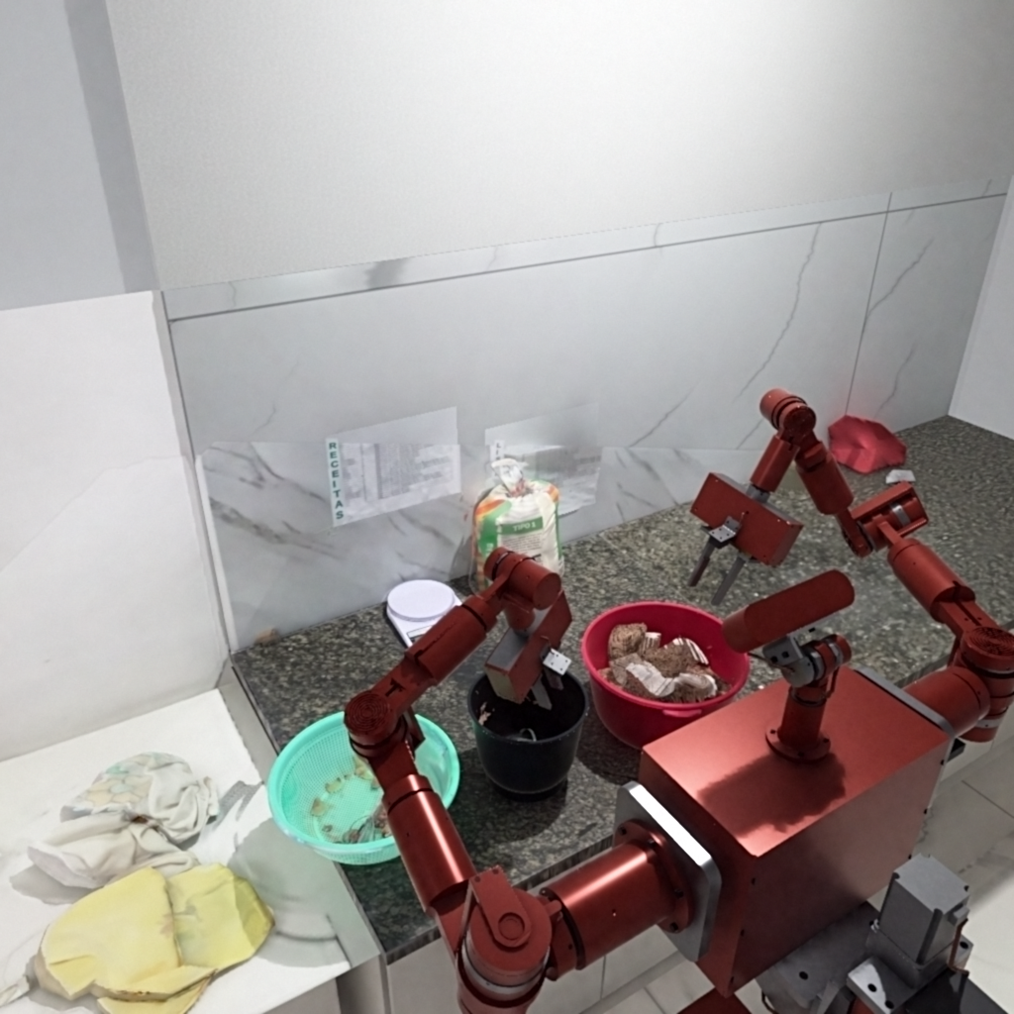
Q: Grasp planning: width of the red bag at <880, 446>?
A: 0.22 metres
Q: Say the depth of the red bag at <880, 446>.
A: 2.49 metres
